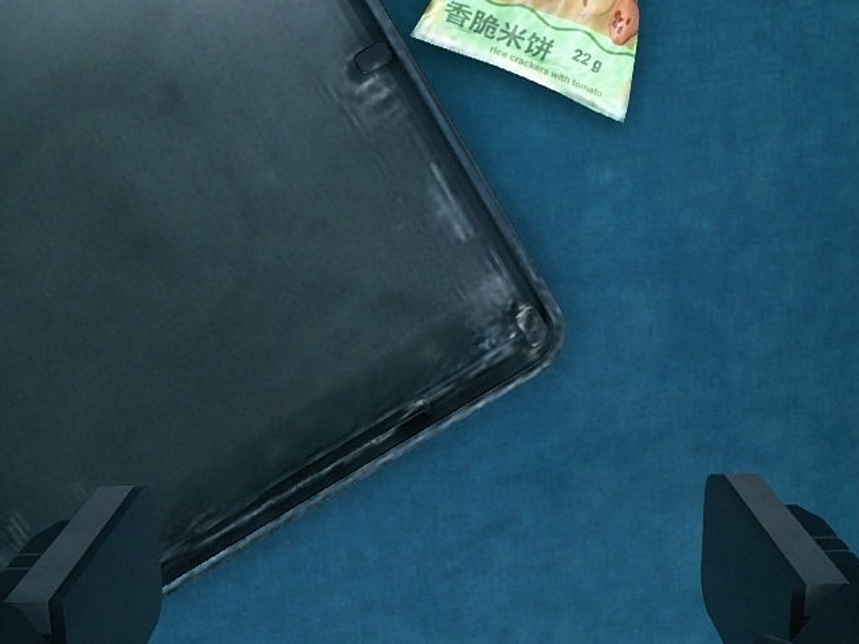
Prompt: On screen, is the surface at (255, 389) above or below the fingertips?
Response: Above.

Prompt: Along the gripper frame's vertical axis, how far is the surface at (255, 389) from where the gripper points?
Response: 67 millimetres down.

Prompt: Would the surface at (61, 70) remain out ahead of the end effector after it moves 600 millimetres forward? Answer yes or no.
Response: No.

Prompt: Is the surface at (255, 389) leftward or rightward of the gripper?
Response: Left.

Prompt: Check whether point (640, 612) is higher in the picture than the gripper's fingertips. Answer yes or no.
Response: No.

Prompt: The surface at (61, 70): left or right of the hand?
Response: Left.

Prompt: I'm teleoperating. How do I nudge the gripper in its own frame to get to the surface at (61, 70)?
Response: 152 millimetres left, 72 millimetres up, 286 millimetres forward.

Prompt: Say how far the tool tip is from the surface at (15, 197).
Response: 335 millimetres.

